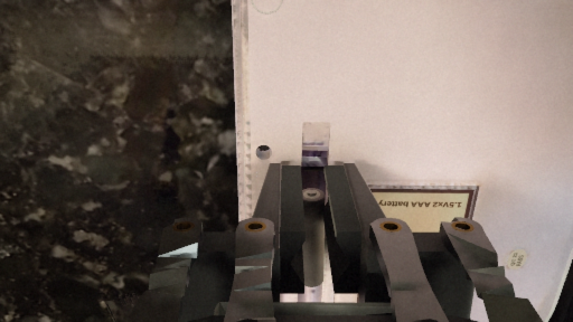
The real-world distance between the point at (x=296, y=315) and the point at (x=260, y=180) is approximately 10.8cm.
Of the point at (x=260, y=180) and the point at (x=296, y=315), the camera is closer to the point at (x=296, y=315).
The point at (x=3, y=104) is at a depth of 24.1cm.
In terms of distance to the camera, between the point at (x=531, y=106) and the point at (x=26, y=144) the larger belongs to the point at (x=26, y=144).
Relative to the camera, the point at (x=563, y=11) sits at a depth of 18.6cm.
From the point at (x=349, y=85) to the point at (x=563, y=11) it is 8.0cm.
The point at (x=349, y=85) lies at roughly 19.9cm from the camera.
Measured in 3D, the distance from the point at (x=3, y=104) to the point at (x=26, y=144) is 2.2cm.
